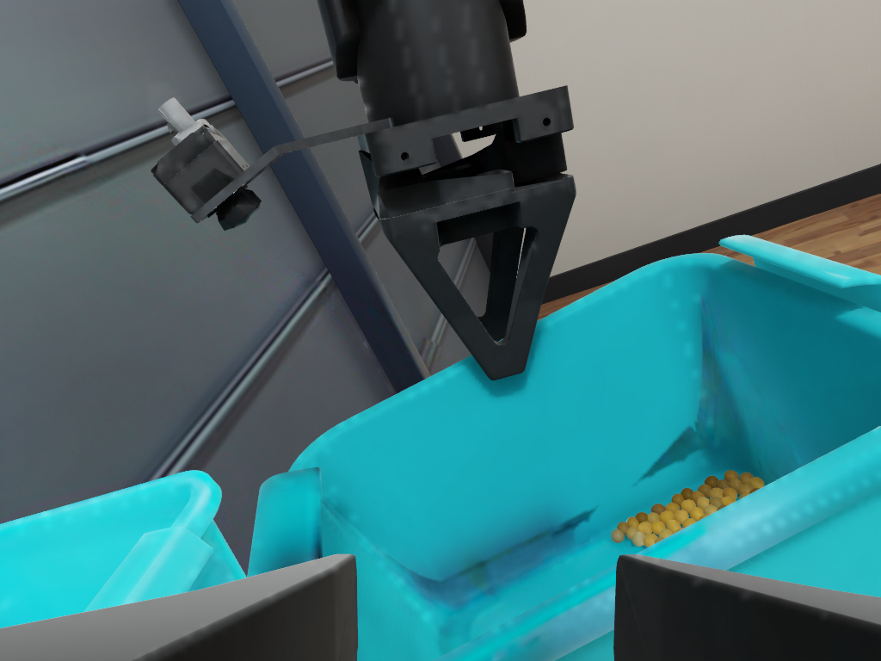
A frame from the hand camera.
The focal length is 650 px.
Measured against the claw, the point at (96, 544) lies left.
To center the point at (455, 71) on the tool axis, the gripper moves 0.1 cm to the left and 10.2 cm up.
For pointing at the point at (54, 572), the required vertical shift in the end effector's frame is down.
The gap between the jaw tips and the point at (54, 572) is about 34.6 cm.
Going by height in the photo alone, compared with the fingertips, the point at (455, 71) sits higher.
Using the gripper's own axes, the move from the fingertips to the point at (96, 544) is 17.6 cm to the left, 10.1 cm down and 23.4 cm forward.
